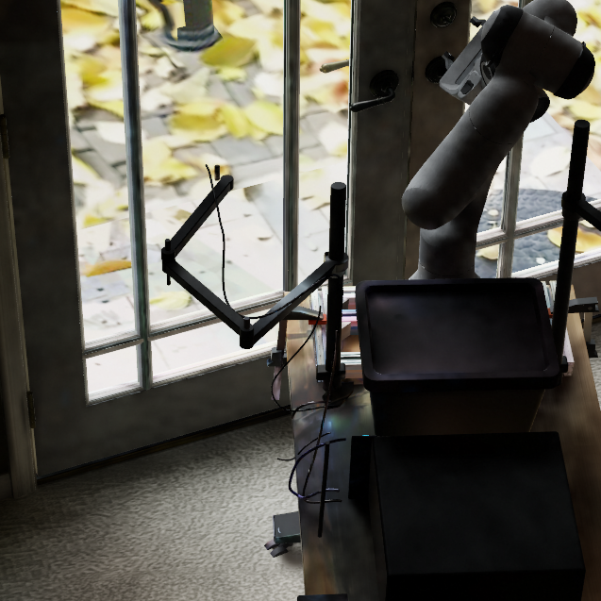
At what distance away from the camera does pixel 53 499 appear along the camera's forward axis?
5.320 meters

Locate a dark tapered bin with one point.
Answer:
[455, 315]

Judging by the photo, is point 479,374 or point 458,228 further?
point 458,228

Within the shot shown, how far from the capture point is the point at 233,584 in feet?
16.800

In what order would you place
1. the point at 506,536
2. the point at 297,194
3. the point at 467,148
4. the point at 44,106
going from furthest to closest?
the point at 297,194, the point at 44,106, the point at 467,148, the point at 506,536

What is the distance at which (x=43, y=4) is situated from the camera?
14.929 feet

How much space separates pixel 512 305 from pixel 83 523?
1336 millimetres

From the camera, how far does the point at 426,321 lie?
4357mm

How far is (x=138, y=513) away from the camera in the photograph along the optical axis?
5288mm

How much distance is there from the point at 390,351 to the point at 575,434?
17.41 inches

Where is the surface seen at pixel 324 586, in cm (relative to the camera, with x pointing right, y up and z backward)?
(4.2, -51.1, -417.3)

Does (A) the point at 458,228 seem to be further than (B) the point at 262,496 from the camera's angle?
No

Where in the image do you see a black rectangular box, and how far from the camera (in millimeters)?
(457,553), 4021 millimeters

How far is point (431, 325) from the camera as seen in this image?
4347 millimetres

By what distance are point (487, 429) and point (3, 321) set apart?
116.2 cm

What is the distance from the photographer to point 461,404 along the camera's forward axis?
14.138ft

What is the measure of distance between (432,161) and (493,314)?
0.309 meters

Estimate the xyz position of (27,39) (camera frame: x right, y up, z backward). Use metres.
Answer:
(-0.534, 0.511, -4.586)

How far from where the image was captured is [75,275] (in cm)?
501.0
